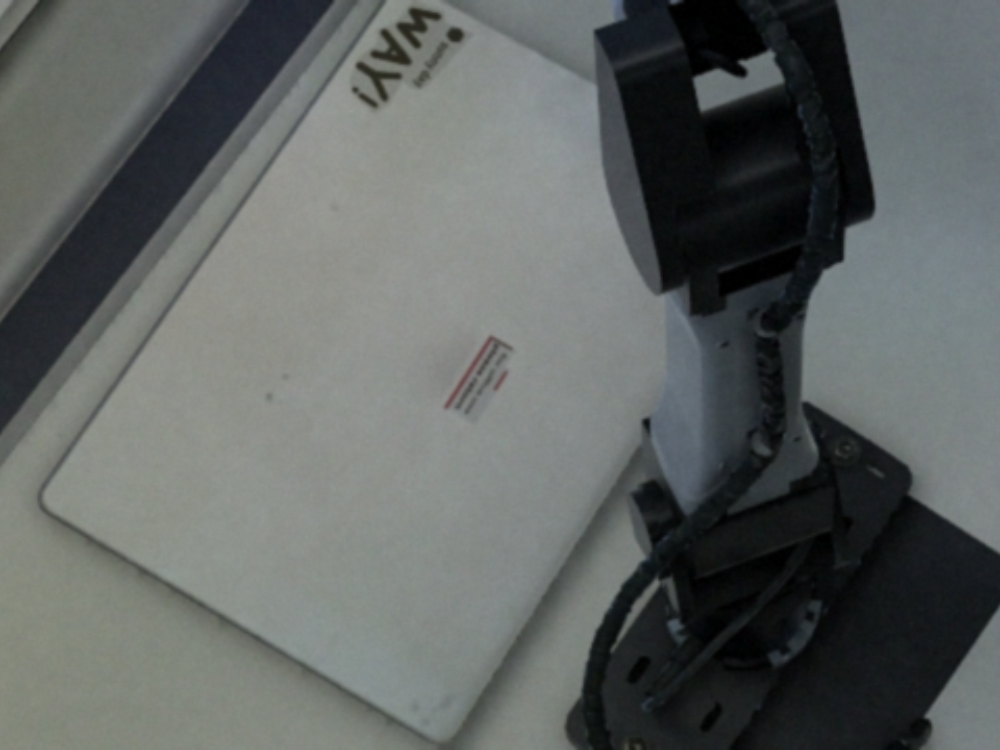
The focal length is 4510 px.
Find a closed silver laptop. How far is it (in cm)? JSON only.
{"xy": [286, 446], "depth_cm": 211.5}
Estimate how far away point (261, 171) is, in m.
2.17
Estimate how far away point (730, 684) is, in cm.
207.9
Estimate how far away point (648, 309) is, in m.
2.14
